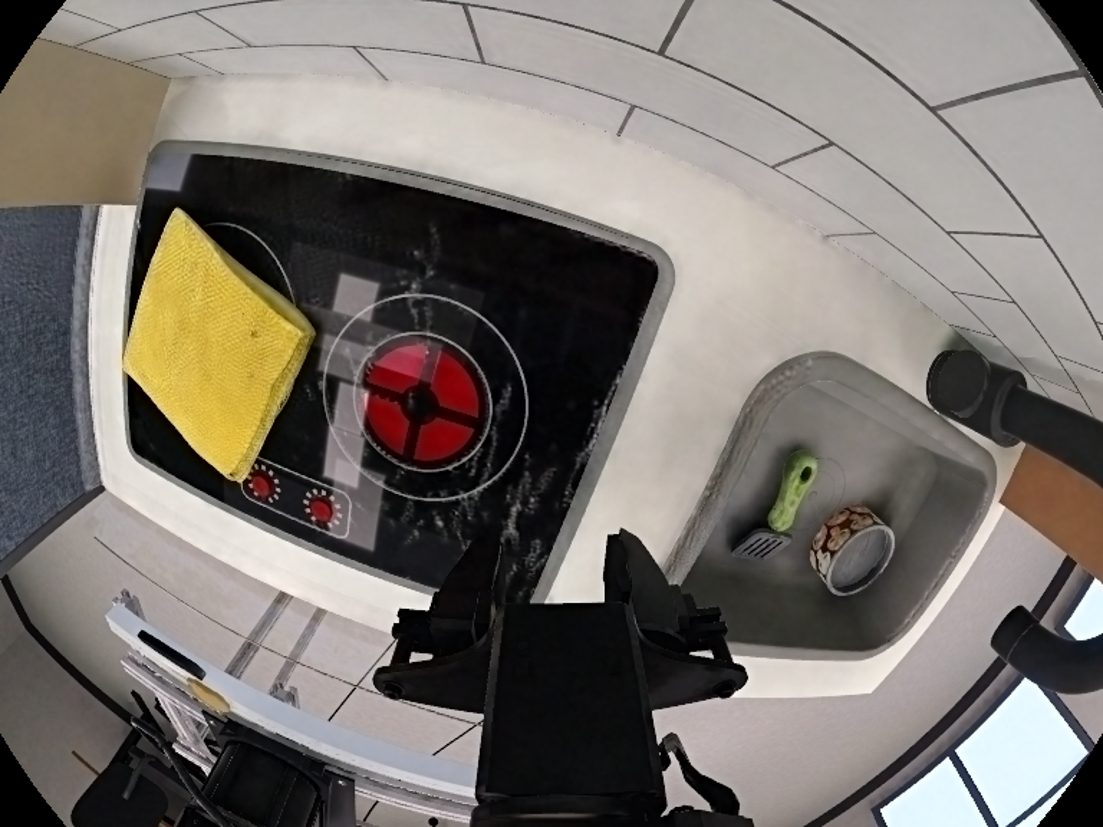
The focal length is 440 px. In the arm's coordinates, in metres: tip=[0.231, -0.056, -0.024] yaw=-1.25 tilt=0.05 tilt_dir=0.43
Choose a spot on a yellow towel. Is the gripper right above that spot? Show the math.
Yellow towel: pixel (204, 332)
Spot straight below the gripper: (557, 501)
Error right in the picture ≈ -0.160 m
Error up in the picture ≈ 0.084 m
Picture right, in the arm's axes = (cos(yaw), sin(yaw)) = (cos(-1.25), sin(-1.25)) = (0.315, -0.949)
Picture up, in the arm's axes = (-sin(yaw), cos(yaw)) = (0.949, 0.315)
Move = error right · picture right + error up · picture up = -0.160 · (0.315, -0.949) + 0.084 · (0.949, 0.315) = (0.029, 0.178) m
New position = tip + move = (0.231, -0.056) + (0.029, 0.178) = (0.260, 0.122) m
Distance to move = √(0.029² + 0.178²) = 0.180 m
Lined up (within 0.02 m)? 0.180 ≥ 0.02, so no
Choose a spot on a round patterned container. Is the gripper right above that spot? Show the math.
Round patterned container: pixel (836, 560)
Spot straight below the gripper: (557, 501)
Error right in the picture ≈ 0.207 m
Error up in the picture ≈ -0.089 m
Picture right, in the arm's axes = (cos(yaw), sin(yaw)) = (cos(-1.25), sin(-1.25)) = (0.315, -0.949)
Picture up, in the arm's axes = (-sin(yaw), cos(yaw)) = (0.949, 0.315)
Move = error right · picture right + error up · picture up = 0.207 · (0.315, -0.949) + (-0.089) · (0.949, 0.315) = (-0.019, -0.224) m
New position = tip + move = (0.231, -0.056) + (-0.019, -0.224) = (0.212, -0.280) m
Distance to move = √((-0.019)² + (-0.224)²) = 0.225 m
Lined up (within 0.02 m)? 0.225 ≥ 0.02, so no
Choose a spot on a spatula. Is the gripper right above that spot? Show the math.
Spatula: pixel (800, 463)
Spot straight below the gripper: (557, 501)
Error right in the picture ≈ 0.154 m
Error up in the picture ≈ -0.010 m, ignoring height (the point only appears above the landing spot because of the viewpoint)
Picture right, in the arm's axes = (cos(yaw), sin(yaw)) = (cos(-1.25), sin(-1.25)) = (0.315, -0.949)
Picture up, in the arm's axes = (-sin(yaw), cos(yaw)) = (0.949, 0.315)
Move = error right · picture right + error up · picture up = 0.154 · (0.315, -0.949) + (-0.010) · (0.949, 0.315) = (0.039, -0.149) m
New position = tip + move = (0.231, -0.056) + (0.039, -0.149) = (0.270, -0.205) m
Distance to move = √(0.039² + (-0.149)²) = 0.154 m
Lined up (within 0.02 m)? 0.154 ≥ 0.02, so no
